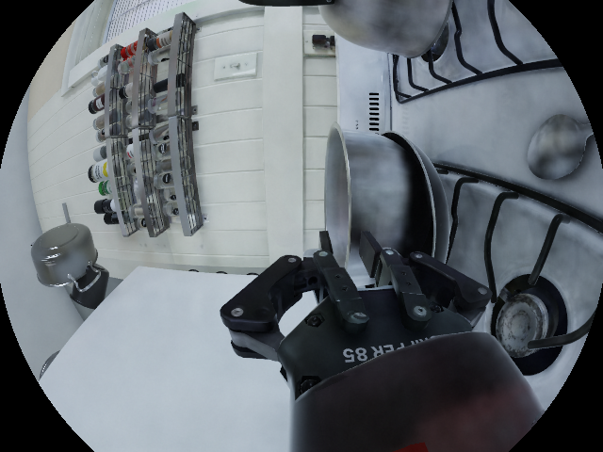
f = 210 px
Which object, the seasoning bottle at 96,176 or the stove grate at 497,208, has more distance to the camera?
seasoning bottle

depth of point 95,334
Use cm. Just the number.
27.5

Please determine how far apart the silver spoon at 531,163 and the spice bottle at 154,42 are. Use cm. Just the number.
74.3

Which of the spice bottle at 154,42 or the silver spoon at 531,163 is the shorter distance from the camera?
silver spoon

